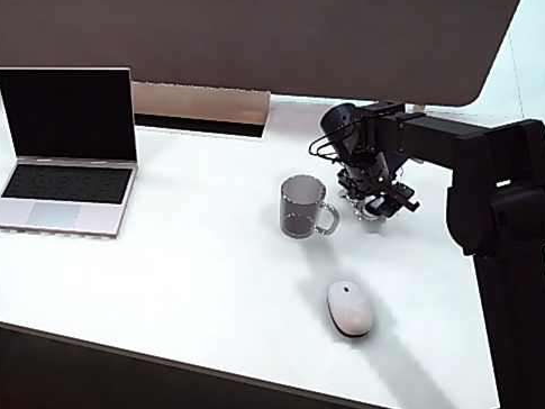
How far does the camera sit from the desk cable hatch at [208, 107]?
(A) 1.240 metres
(B) 0.575 metres
Answer: (A) 1.240 metres
how far is the spot at [499, 172] from the smoky glass mug at [310, 193] in real life
(A) 0.180 metres
(B) 0.858 metres
(C) 0.393 metres
(D) 1.876 metres
Answer: (C) 0.393 metres
Tell me the distance from the camera to the laptop at [54, 194].
(A) 0.589 metres
(B) 1.001 metres
Answer: (B) 1.001 metres
Say the depth of the white mouse at [347, 299].
(A) 0.845 metres
(B) 0.237 metres
(C) 0.447 metres
Answer: (A) 0.845 metres
Checking: how far is the spot at [247, 310] from my camera right now?
(A) 0.855 metres
(B) 0.141 metres
(C) 0.469 metres
(D) 0.257 metres
Answer: (A) 0.855 metres
